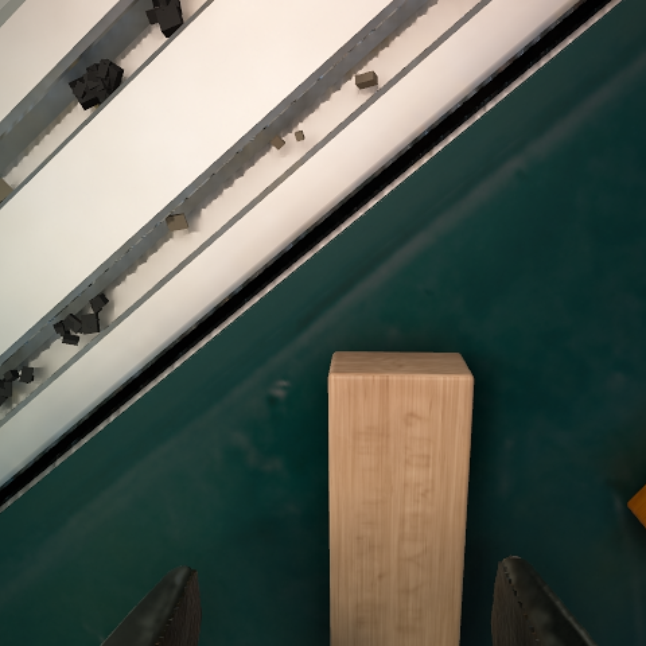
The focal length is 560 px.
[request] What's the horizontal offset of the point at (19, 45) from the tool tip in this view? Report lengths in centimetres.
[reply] left by 5.7 cm
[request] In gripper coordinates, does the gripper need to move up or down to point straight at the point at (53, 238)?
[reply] up
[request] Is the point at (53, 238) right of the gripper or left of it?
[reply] left
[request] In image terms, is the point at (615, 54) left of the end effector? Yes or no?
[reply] no
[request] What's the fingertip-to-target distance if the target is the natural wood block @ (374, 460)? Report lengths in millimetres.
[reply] approximately 22 mm
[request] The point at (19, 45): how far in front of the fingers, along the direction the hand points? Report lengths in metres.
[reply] approximately 0.045 m
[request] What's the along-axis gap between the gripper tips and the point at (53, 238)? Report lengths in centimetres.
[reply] approximately 3.7 cm
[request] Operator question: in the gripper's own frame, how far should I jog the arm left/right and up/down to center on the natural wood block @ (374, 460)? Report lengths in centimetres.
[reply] right by 0.6 cm; up by 1.8 cm
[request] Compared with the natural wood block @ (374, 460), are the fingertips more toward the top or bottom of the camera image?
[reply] bottom
